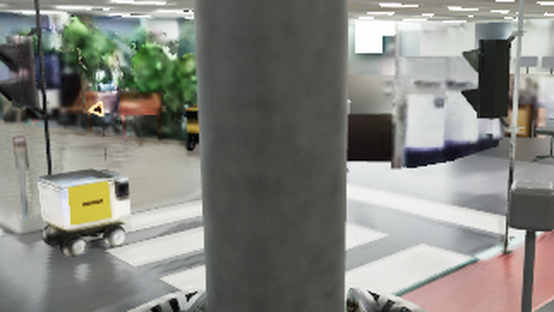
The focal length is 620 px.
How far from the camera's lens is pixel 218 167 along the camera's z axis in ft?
0.233

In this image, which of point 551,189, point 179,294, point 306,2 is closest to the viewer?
point 306,2

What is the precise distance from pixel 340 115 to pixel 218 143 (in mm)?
15

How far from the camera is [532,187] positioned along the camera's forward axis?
109.2 cm

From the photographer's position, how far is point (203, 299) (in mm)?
92

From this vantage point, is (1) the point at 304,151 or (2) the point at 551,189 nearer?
(1) the point at 304,151

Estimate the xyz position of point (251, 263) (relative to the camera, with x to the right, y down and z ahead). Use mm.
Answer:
(-3, 12, 71)

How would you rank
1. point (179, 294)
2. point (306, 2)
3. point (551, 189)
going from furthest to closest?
point (551, 189)
point (179, 294)
point (306, 2)

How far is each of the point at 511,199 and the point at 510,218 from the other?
36 mm

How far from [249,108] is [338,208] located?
0.67 inches

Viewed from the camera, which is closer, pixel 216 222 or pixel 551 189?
pixel 216 222

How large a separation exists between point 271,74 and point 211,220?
0.019 meters

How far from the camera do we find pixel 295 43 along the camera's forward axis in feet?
0.217

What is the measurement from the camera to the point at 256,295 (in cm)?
7.2

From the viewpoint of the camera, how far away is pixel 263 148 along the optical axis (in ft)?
0.224

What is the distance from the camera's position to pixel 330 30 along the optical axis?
2.68 inches

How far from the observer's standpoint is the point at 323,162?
0.071 metres

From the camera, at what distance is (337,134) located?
0.236ft

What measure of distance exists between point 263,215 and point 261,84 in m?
0.015

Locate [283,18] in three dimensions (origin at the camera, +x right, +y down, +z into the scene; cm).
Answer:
(0.1, -1.4, 6.5)

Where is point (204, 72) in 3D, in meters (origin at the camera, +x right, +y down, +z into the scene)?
(-0.008, -0.009, 0.071)
